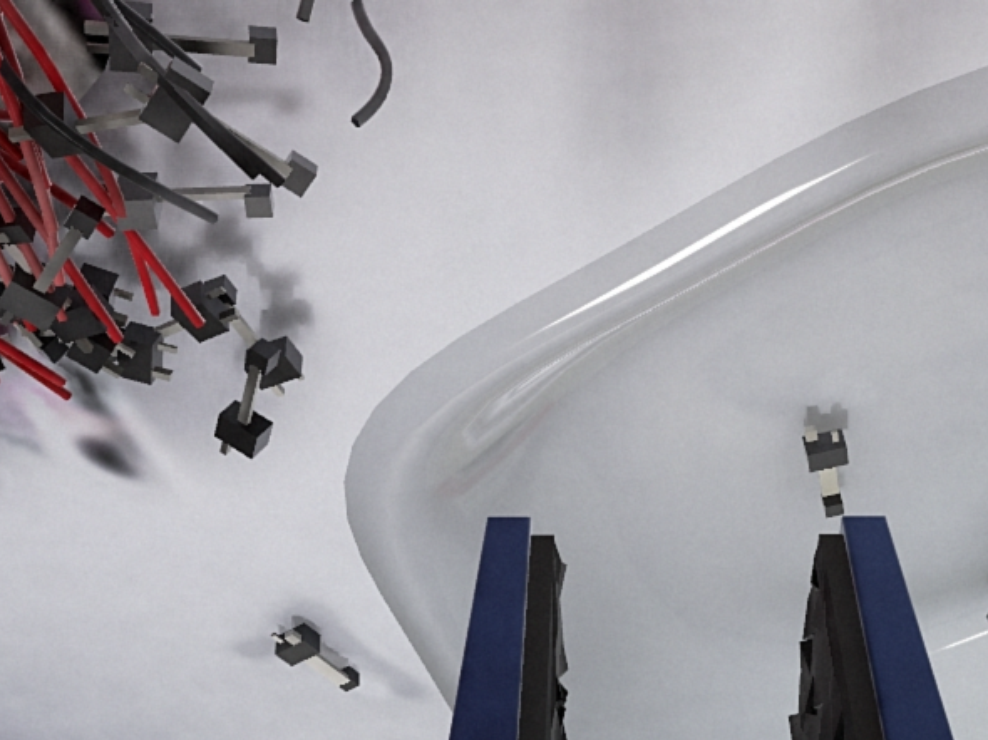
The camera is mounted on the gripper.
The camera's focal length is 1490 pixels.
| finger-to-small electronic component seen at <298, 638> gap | 5 in |
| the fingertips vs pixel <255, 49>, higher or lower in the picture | lower |
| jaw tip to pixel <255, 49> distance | 3 in |
